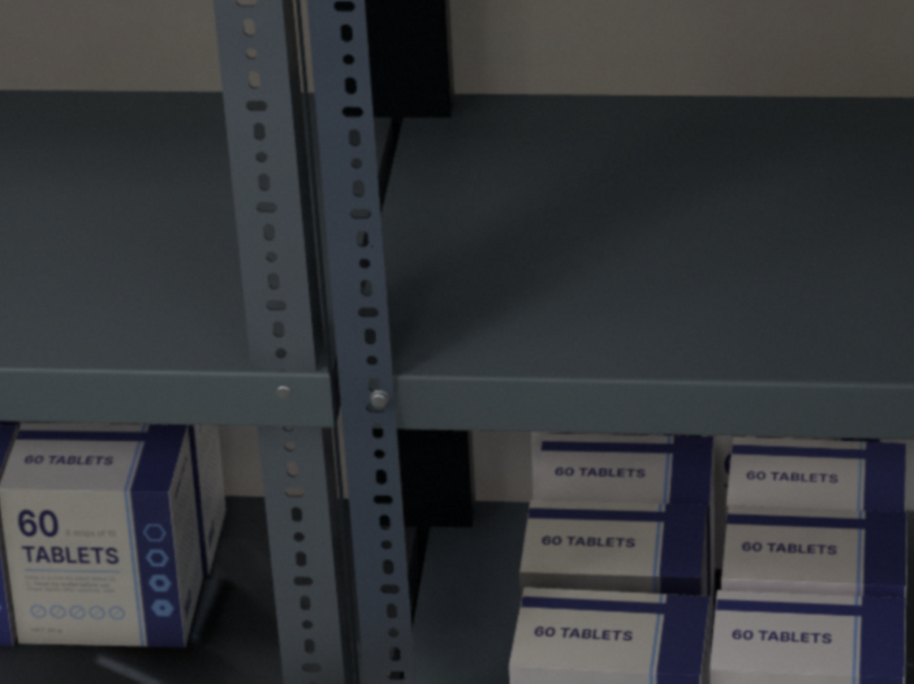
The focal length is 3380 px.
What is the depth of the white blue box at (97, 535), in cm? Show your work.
Physical size ≈ 16.0 cm
Edge pixels: (4, 535), (197, 535)
Size in the image = 197 − 4 = 193 px
Depth = focal length × physical size / size in the image = 3380 × 16.0 / 193 = 280.2 cm
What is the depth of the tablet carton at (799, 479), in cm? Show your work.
Physical size ≈ 13.5 cm
Edge pixels: (728, 479), (905, 479)
Size in the image = 905 − 728 = 177 px
Depth = focal length × physical size / size in the image = 3380 × 13.5 / 177 = 257.8 cm
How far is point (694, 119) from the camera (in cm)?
257.6
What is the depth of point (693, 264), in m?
2.39
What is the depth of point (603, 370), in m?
2.28
